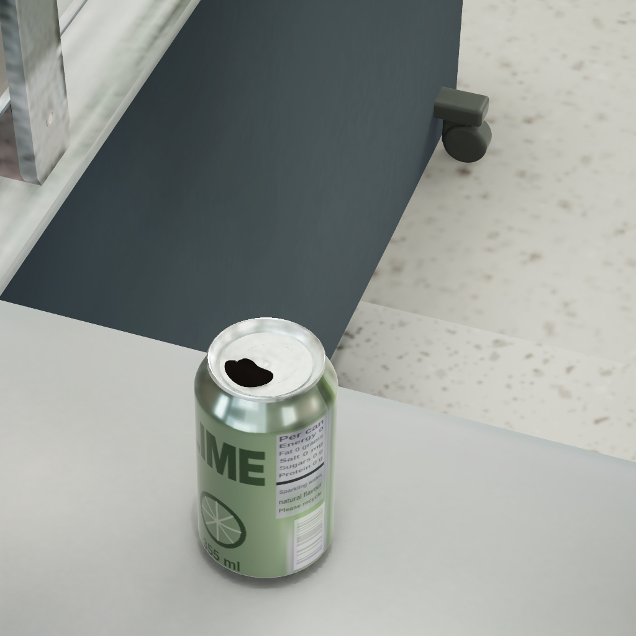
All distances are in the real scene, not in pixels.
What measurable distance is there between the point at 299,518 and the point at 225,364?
79 millimetres

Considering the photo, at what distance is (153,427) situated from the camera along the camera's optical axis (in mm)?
1102

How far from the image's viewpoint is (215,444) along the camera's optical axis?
0.968 metres

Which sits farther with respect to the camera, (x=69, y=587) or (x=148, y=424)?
(x=148, y=424)

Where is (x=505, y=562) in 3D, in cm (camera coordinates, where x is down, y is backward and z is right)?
(11.8, -103.8, 9.0)

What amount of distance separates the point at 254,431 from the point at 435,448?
0.168 m

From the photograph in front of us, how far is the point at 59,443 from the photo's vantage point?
1092mm

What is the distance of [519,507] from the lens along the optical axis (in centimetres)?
106.5

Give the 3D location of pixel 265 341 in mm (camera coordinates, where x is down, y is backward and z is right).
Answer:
(11, -978, -24)

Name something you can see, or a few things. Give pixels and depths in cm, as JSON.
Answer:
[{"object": "green can", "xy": [250, 455], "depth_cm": 96.1}]

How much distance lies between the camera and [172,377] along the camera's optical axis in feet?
3.704

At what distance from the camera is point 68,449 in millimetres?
1089

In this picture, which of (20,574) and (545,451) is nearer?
(20,574)

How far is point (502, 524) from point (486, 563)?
0.089 feet

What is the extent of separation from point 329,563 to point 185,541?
0.233 feet

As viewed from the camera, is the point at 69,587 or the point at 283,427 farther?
the point at 69,587

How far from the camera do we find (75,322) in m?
1.160

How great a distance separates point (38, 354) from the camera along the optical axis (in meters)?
1.141
